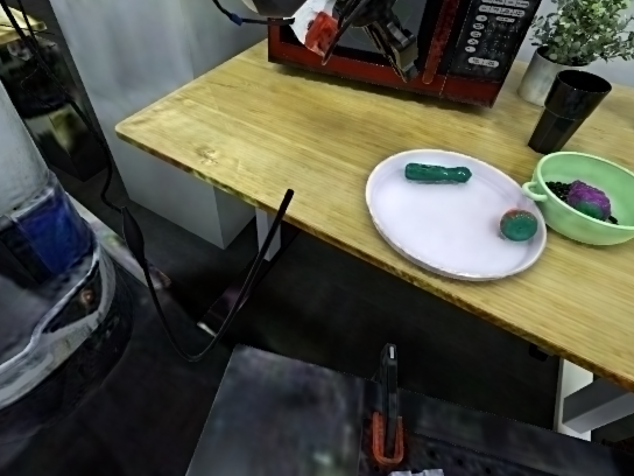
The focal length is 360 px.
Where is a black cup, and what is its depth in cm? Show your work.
Location: (549, 134)
Opposite edges: (546, 96), (580, 124)
Size in pixels = √((580 - 546)² + (124 - 96)²) = 44 px
True size ≈ 7.1 cm
Depth = focal length · true size / size in pixels = 360 · 7.1 / 44 = 58.1 cm
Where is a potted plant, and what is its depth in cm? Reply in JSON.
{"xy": [558, 55], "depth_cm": 66.4}
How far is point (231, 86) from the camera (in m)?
0.788
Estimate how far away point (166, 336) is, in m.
1.214
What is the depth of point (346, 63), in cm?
75.2
